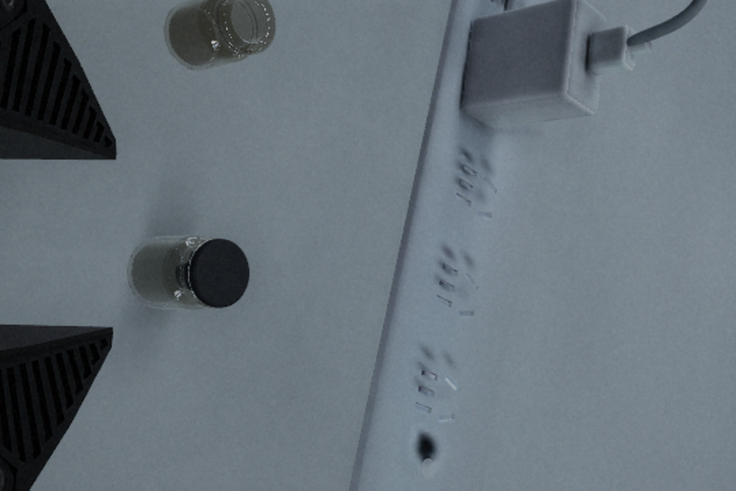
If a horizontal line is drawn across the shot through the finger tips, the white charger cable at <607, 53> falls above it.
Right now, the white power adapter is 0.214 meters from the gripper tips.
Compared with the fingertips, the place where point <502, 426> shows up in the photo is lower.
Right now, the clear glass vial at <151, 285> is 0.062 meters from the gripper tips.
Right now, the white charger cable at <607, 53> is 0.222 meters from the gripper tips.
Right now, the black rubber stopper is 0.056 meters from the gripper tips.
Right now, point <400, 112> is 0.181 meters from the gripper tips.
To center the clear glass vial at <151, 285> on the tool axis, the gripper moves 0.001 meters to the right and 0.011 meters down.
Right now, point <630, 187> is 0.347 meters from the gripper tips.
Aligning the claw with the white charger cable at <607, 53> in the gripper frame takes 0.142 meters to the right and 0.072 meters up.
